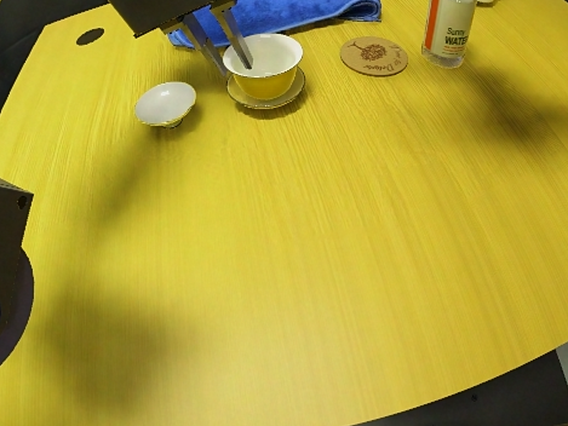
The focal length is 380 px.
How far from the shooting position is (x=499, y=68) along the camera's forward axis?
457mm

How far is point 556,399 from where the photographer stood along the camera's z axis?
1.613 ft

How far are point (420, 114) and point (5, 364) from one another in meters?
0.52

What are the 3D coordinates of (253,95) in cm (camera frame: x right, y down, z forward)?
(-3.3, -13.2, 40.6)

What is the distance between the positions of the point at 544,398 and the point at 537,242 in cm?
40.4

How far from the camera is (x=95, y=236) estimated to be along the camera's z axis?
0.35 metres

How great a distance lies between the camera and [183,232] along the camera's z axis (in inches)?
13.60

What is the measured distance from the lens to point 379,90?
437 millimetres

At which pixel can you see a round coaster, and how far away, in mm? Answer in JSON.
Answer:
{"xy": [377, 52], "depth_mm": 474}

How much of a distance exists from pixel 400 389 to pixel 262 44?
390mm

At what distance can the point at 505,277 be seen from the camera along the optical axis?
30.0cm

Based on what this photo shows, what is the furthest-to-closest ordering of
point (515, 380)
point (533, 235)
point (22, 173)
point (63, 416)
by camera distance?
point (515, 380) > point (22, 173) > point (533, 235) > point (63, 416)

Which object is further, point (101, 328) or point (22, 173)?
point (22, 173)

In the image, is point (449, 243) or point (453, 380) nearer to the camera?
point (453, 380)

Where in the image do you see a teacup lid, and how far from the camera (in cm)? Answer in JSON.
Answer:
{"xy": [164, 103], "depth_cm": 42.1}

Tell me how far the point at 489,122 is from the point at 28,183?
57.1cm

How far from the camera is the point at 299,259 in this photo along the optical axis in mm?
325

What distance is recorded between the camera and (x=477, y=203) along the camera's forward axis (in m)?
0.34

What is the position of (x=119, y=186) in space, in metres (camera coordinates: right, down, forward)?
(-0.178, -0.027, 0.380)
